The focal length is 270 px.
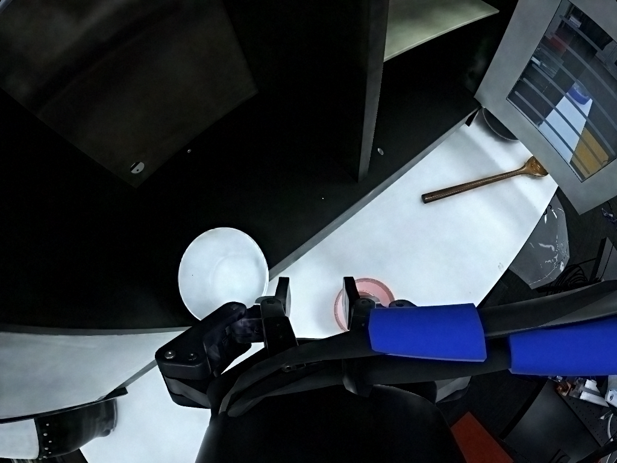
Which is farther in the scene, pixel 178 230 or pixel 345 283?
pixel 178 230

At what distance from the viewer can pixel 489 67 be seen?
0.295 meters

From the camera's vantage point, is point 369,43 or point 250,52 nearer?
point 369,43

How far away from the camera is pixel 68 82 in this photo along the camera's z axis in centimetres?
18.8

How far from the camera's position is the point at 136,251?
289mm

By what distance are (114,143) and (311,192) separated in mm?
308

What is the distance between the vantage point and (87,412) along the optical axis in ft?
0.949

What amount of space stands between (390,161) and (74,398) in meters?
0.582

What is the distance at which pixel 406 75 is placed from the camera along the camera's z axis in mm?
399

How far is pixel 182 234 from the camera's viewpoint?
36.6cm

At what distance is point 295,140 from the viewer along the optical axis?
0.384 metres

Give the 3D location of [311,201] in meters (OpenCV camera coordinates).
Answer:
(0.004, -0.040, 0.353)

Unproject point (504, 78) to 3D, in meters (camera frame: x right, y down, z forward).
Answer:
(0.306, -0.240, 0.286)

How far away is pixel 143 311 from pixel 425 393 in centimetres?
26.1

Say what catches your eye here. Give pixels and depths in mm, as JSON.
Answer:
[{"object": "wooden spoon", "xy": [534, 170], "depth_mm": 388}]

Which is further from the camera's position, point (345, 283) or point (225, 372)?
point (345, 283)

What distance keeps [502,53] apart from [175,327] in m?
0.579

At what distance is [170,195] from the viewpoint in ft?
1.274
